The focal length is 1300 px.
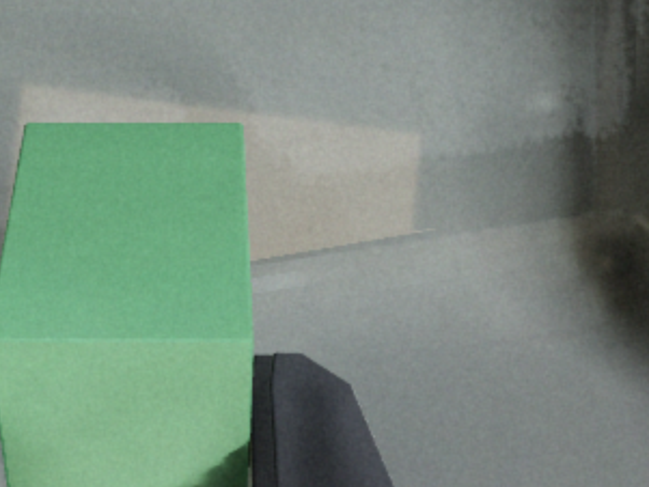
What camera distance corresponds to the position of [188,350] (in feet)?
0.411

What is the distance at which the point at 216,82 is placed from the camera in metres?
0.237

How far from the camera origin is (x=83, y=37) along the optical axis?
0.228 metres

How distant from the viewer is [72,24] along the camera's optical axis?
0.227 meters

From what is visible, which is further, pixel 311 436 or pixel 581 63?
pixel 581 63

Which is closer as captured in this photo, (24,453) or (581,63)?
(24,453)

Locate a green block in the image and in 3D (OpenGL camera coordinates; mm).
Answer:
(149, 345), at (-17, -10, -125)

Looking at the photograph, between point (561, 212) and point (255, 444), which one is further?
point (561, 212)

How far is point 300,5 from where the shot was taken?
228mm

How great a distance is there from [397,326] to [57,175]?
0.133 m

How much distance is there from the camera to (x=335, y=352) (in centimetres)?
26.5

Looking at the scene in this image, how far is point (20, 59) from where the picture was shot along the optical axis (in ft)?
0.754

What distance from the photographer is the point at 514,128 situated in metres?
0.249

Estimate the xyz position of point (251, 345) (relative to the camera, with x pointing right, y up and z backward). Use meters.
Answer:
(-0.007, -0.010, -0.126)

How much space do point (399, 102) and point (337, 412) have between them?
4.54 inches

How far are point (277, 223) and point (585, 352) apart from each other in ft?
0.214

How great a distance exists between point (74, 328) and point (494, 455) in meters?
0.138

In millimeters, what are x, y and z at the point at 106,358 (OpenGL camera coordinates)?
(-21, -11, -125)
